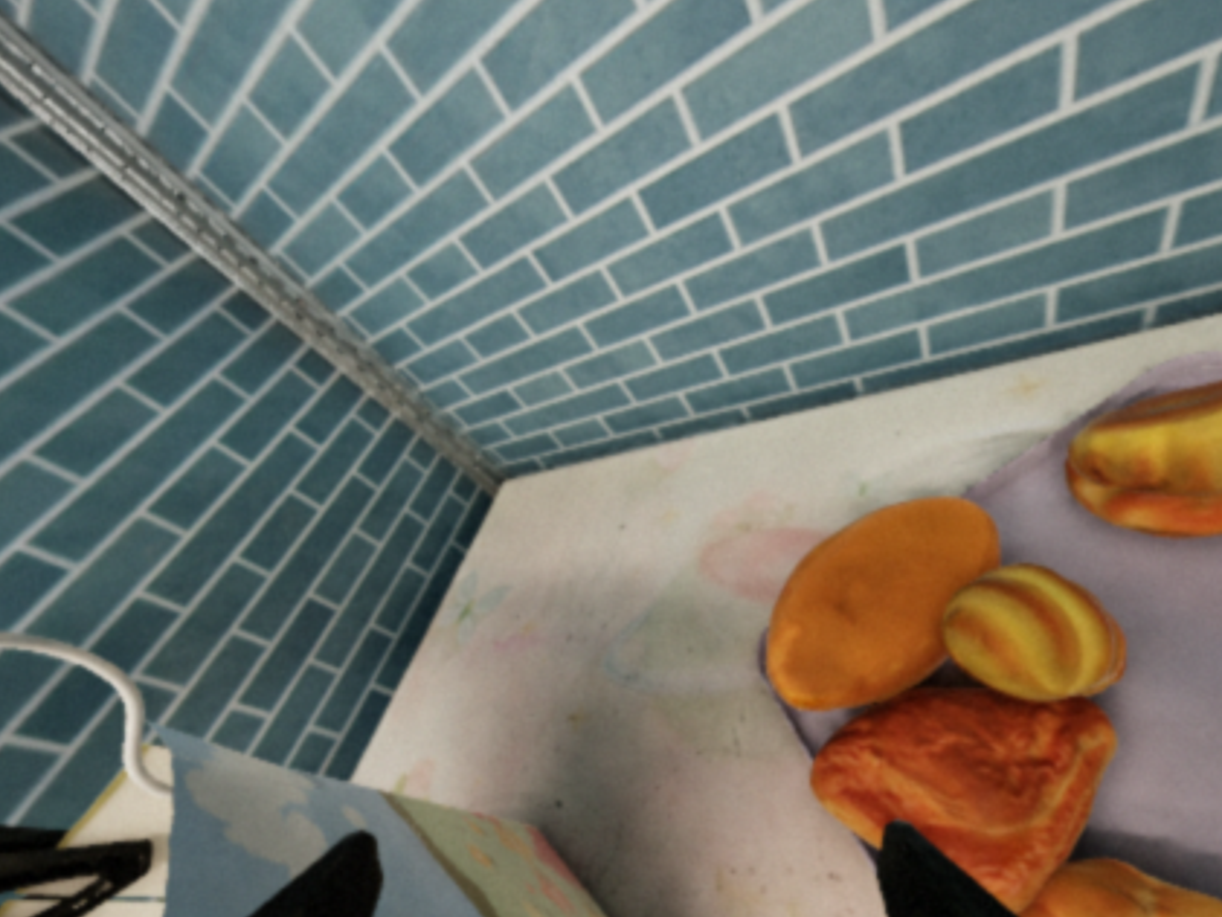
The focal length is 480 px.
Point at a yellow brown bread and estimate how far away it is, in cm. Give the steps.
Pixel: (1159, 430)
Endpoints: (1189, 389), (1212, 492)
Span in pixels = sqrt((1212 - 1189)**2 + (492 - 389)**2) = 106 px
Actual span ~ 5.8 cm
Distance from the camera = focal length * actual span / span in pixels = 480 * 5.8 / 106 = 26.3 cm
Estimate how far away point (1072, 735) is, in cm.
22.7
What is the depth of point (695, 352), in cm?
50.4
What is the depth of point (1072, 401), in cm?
36.0
